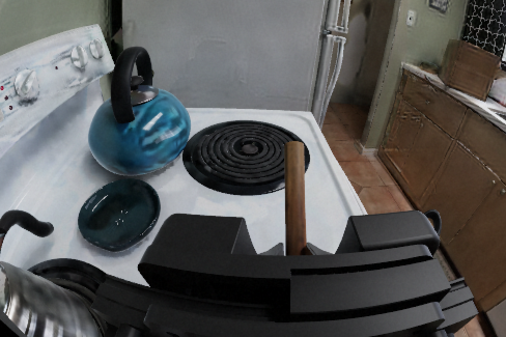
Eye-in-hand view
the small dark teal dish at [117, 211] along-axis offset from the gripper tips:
0.09 m
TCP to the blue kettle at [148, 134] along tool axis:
0.18 m
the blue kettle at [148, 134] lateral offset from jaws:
0.21 m left
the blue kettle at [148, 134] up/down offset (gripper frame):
0.01 m up
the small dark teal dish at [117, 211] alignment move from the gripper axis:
0.25 m left and 0.07 m down
